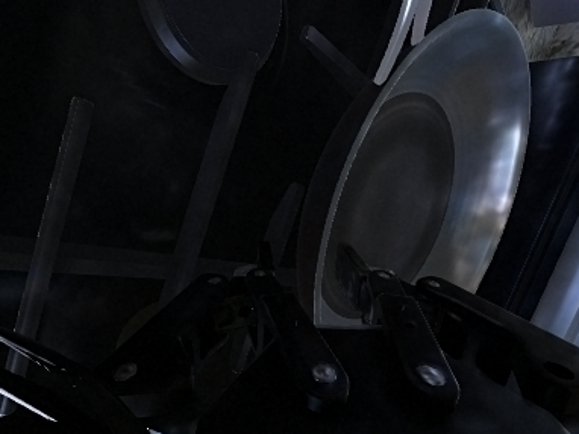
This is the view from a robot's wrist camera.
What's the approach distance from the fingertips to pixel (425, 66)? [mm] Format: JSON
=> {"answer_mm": 63}
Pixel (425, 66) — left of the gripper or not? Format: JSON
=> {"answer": false}
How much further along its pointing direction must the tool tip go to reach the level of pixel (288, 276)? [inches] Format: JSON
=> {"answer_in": 0.9}
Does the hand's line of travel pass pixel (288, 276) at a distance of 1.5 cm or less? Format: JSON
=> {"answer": false}
